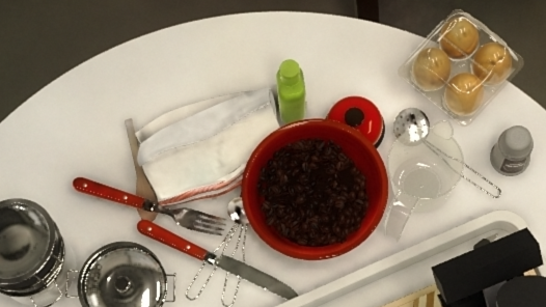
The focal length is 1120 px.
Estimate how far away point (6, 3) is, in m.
2.201
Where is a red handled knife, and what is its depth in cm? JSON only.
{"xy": [143, 224], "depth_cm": 129.2}
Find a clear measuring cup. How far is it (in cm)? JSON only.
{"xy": [420, 149], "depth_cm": 127.3}
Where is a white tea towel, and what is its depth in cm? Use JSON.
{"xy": [231, 130], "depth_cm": 129.9}
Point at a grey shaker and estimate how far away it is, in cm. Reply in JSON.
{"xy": [518, 150], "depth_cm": 122.4}
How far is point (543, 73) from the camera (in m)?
2.086
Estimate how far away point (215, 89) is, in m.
1.338
